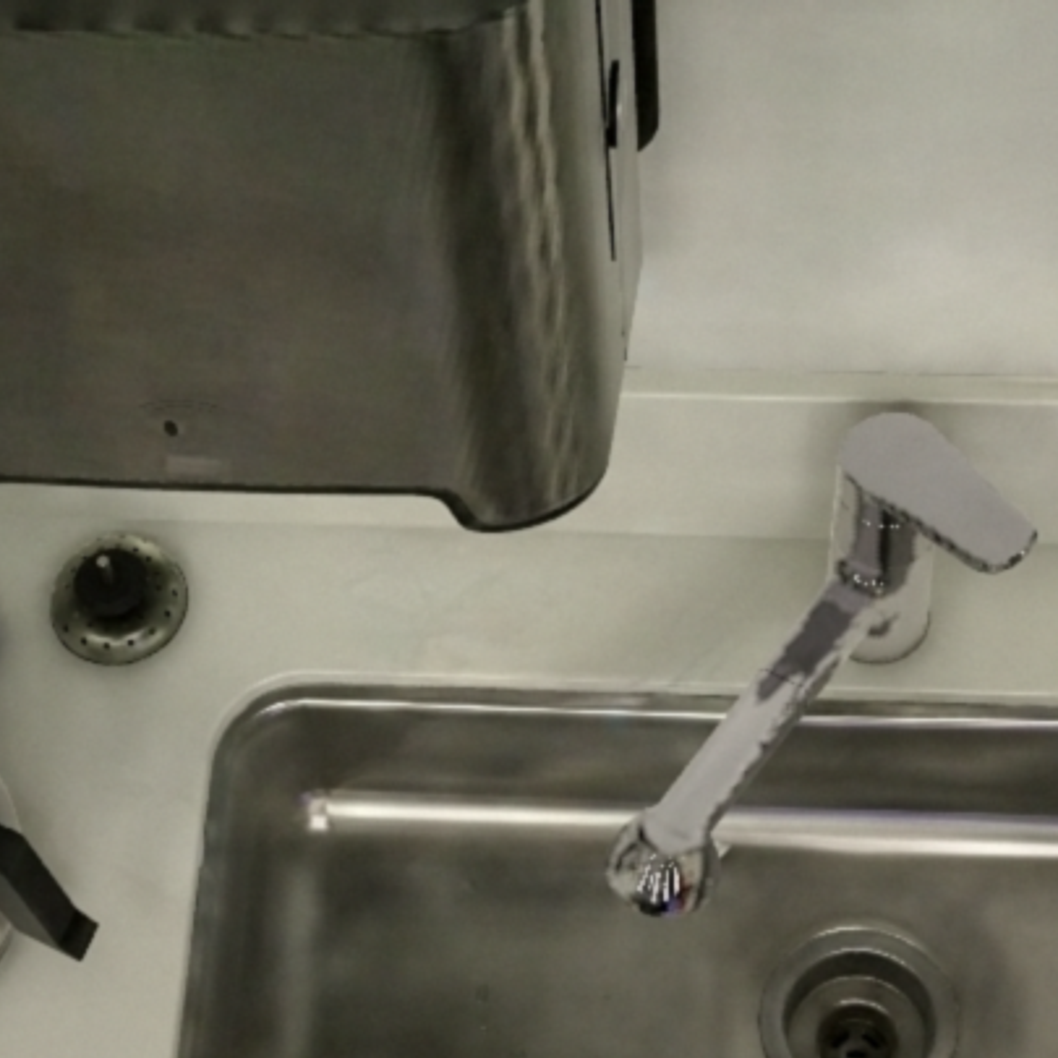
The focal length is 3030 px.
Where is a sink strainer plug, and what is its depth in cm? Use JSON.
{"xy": [105, 576], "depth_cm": 168.4}
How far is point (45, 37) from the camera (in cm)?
102.2
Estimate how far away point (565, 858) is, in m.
1.783
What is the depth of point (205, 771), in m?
1.672
